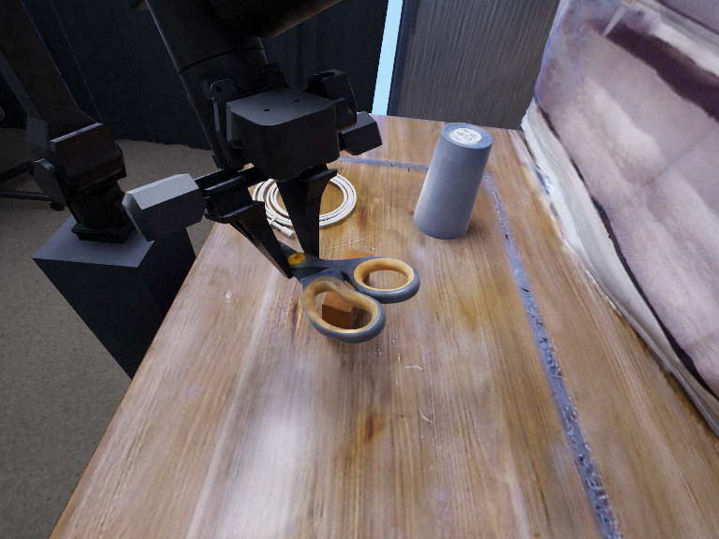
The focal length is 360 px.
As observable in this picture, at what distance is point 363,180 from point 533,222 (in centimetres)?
30.7

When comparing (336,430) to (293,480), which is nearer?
(293,480)

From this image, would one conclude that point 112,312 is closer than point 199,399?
No

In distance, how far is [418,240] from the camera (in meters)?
0.573

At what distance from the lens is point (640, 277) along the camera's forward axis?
18.59 inches

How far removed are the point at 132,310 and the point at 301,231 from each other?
417 mm

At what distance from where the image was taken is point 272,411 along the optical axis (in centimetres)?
37.5

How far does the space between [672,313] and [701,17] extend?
0.411 metres

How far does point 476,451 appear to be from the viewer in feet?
1.194

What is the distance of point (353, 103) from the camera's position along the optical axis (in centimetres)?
21.9

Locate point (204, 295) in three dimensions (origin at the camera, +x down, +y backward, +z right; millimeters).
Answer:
(33, -467, -198)

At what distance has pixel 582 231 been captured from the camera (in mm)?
585

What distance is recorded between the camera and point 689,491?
355 millimetres

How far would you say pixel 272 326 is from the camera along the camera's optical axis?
44.4cm

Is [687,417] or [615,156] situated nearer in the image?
[687,417]

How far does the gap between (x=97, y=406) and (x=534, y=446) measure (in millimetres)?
1350

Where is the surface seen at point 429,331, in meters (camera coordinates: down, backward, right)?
(0.078, -0.457, 0.087)
